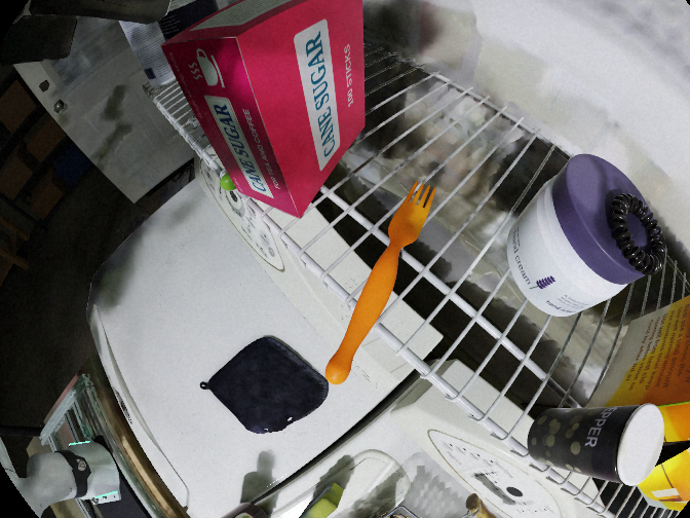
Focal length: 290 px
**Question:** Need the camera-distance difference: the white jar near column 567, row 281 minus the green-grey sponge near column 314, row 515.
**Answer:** About -15.7cm.

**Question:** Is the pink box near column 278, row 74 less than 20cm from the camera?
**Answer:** Yes.

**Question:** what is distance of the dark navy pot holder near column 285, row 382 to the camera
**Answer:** About 45.3cm.

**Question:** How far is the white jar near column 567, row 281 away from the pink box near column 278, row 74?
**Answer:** About 20.1cm.

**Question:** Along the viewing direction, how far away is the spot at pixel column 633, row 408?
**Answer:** About 7.1cm.

